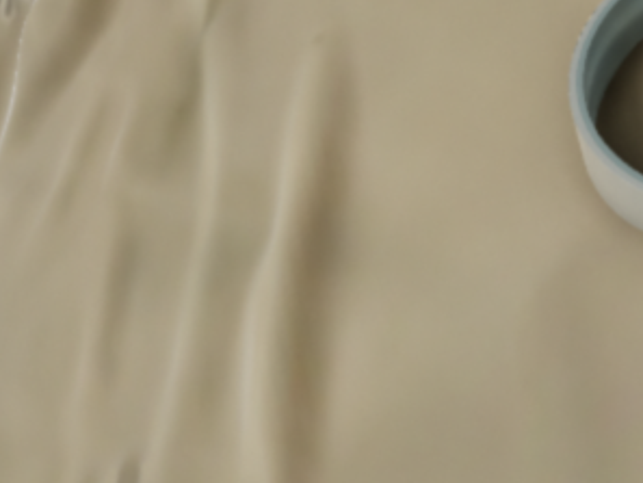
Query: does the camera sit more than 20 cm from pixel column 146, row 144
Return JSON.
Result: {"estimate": true}
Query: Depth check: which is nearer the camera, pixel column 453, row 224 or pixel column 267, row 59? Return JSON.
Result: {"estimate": "pixel column 453, row 224"}
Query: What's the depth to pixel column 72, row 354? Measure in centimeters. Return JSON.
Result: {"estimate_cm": 29.6}
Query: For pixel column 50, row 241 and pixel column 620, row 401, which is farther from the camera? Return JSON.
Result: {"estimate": "pixel column 50, row 241"}
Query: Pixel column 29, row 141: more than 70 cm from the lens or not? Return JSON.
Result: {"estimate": false}
